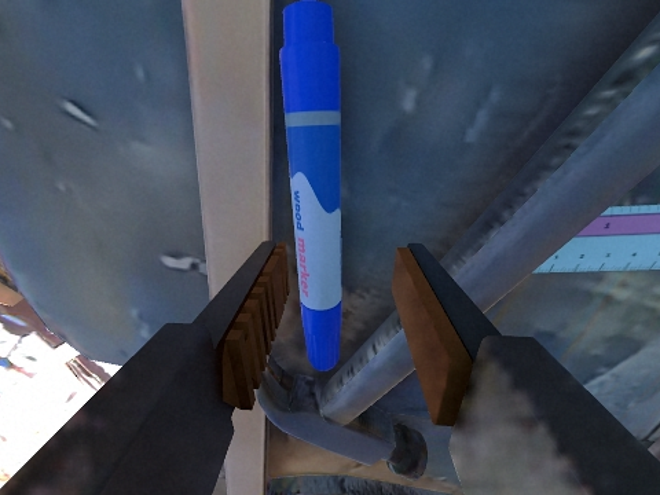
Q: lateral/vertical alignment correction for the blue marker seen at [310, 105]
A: Left: 0.011 m / up: 0.043 m.
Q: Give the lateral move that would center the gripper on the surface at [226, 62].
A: Left: 0.039 m.
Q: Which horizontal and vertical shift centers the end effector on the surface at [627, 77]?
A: Right: 0.073 m / up: 0.048 m.
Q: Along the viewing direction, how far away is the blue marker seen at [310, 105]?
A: 0.079 m.
